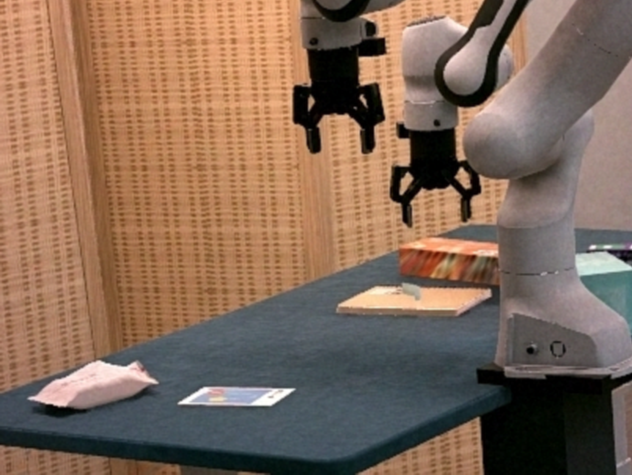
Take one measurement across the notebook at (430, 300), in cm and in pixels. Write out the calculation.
Real size ≈ 22.1 cm
Endpoints: (349, 299), (482, 301)
Apparent size = √((482 - 349)² + (301 - 299)²) = 133 px
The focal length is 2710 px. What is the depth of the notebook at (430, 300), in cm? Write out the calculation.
Depth = focal length × real size / apparent size = 2710 × 22.1 / 133 = 450.3 cm
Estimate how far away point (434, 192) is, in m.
5.410
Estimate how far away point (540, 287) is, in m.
3.829
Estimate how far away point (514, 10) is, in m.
4.225
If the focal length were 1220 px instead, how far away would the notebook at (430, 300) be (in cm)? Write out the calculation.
Depth = focal length × real size / apparent size = 1220 × 22.1 / 133 = 202.7 cm
